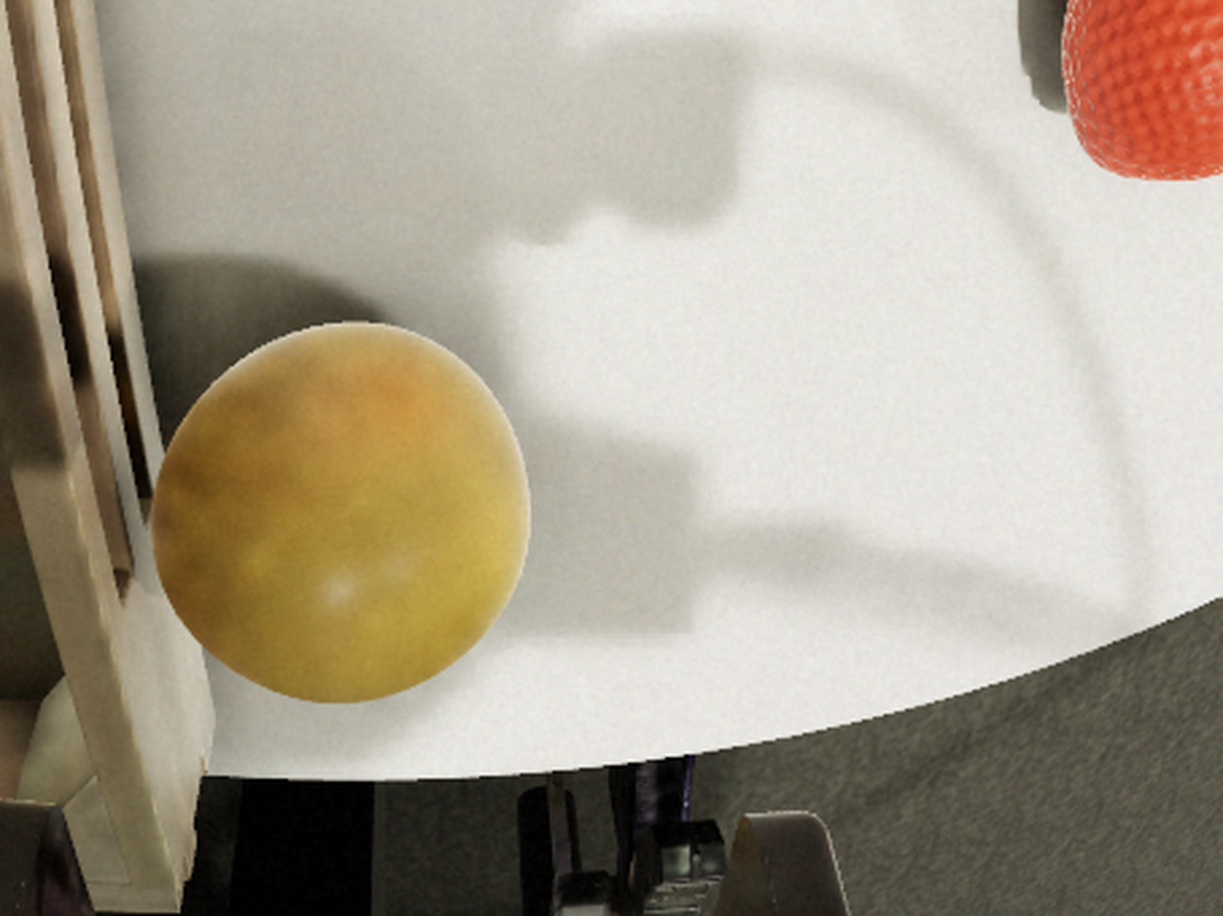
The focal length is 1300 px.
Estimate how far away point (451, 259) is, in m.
0.215
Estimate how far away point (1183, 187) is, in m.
0.211
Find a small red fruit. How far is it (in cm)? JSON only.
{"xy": [1148, 39], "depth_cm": 16.2}
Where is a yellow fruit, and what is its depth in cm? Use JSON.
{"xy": [305, 497], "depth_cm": 17.6}
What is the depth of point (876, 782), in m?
1.335
